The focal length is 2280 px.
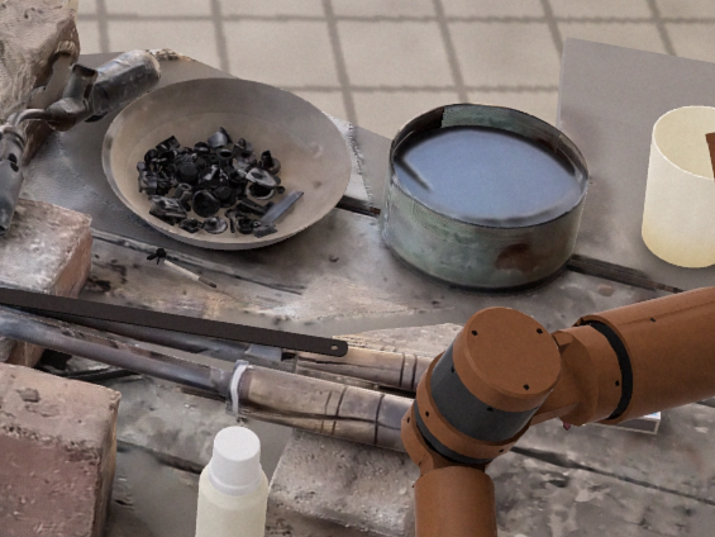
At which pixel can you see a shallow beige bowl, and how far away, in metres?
(306, 169), 1.917 metres

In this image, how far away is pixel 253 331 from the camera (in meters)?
1.634

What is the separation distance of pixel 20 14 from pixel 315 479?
51.5 centimetres

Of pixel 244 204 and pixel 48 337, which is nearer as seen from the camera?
pixel 48 337

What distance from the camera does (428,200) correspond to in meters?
1.849

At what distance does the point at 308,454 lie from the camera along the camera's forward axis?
1.597 metres

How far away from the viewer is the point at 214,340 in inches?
64.53

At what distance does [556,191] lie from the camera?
1.875 meters

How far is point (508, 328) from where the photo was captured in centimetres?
137.3

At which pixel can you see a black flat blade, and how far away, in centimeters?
[53,307], 165.2 centimeters

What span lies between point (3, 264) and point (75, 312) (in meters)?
0.098

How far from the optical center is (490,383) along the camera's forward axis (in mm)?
1344

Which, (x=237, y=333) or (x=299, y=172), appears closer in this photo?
(x=237, y=333)

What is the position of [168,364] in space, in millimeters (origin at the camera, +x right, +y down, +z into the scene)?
(-134, 68, 1615)

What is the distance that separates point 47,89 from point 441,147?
330 millimetres

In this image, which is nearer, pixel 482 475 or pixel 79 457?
pixel 482 475

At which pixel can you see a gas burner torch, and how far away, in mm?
(137, 70), 1942 mm

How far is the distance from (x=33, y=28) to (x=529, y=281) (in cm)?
45.3

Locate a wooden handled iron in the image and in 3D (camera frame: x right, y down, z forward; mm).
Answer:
(279, 407), at (-55, 97, 1591)

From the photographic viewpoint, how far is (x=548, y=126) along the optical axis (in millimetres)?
1905

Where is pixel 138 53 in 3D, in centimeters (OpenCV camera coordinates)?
(-18.9, -18.5, 196.9)
